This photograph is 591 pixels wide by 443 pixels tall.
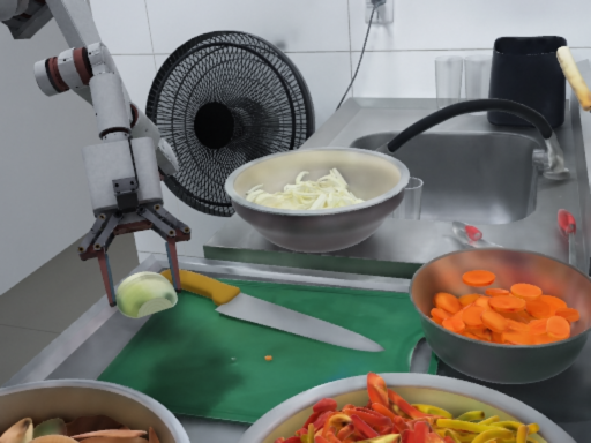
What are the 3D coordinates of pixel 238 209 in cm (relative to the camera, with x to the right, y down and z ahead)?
(-9.2, -2.0, 113.2)

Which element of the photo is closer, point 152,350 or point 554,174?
point 152,350

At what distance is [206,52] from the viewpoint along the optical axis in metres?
1.735

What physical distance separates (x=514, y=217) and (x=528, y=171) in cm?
12.6

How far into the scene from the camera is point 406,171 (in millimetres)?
1172

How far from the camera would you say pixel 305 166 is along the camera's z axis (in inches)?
52.26

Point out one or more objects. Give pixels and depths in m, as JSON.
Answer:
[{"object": "carrot slice", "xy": [471, 316], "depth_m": 0.860}, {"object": "peeled onion", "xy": [146, 285], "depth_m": 0.801}, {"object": "black tap", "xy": [396, 140], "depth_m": 1.298}, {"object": "yellow handled kitchen knife", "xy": [230, 300], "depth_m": 1.036}]

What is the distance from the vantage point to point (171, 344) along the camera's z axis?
0.960 m

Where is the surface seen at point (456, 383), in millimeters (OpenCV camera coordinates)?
(164, 166, 715)

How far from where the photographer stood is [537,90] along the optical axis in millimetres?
1612

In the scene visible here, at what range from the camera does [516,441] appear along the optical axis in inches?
24.70

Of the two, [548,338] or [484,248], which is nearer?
[548,338]

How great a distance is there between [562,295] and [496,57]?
0.882m

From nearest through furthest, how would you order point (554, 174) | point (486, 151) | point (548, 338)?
point (548, 338) → point (554, 174) → point (486, 151)

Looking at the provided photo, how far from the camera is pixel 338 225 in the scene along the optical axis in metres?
1.061

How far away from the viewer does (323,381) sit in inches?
33.83

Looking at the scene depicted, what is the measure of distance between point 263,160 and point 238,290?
1.031 feet

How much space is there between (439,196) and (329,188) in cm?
56.4
